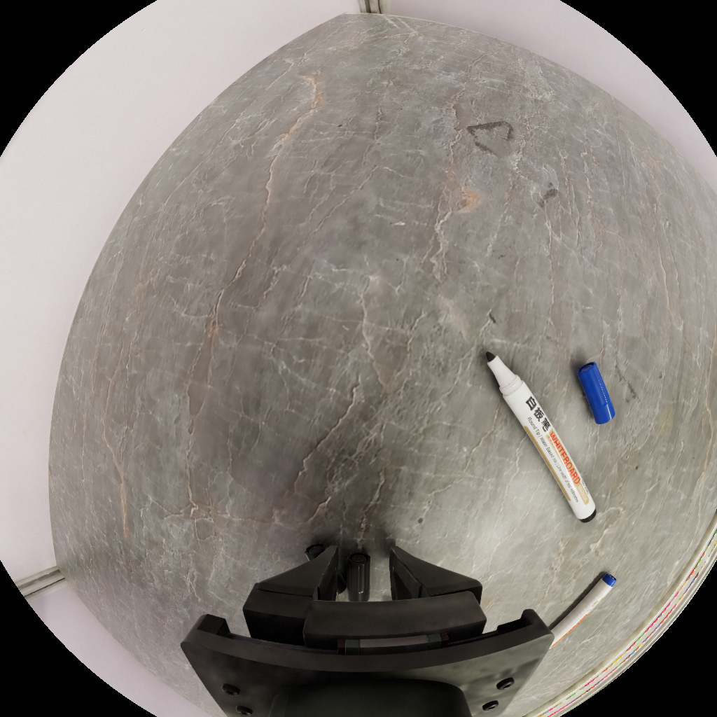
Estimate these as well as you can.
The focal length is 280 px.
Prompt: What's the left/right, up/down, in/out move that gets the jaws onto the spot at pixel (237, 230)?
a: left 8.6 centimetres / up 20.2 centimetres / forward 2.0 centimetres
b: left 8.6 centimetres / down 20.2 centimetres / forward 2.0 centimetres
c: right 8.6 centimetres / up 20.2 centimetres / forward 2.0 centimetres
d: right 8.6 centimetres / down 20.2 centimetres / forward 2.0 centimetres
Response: a: left 8.6 centimetres / up 20.2 centimetres / forward 2.0 centimetres

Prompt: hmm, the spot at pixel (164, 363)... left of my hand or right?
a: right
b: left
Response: b: left

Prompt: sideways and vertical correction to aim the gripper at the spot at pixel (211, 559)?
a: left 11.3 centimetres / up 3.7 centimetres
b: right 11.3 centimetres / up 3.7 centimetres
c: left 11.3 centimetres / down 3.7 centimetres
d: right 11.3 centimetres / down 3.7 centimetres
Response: c: left 11.3 centimetres / down 3.7 centimetres

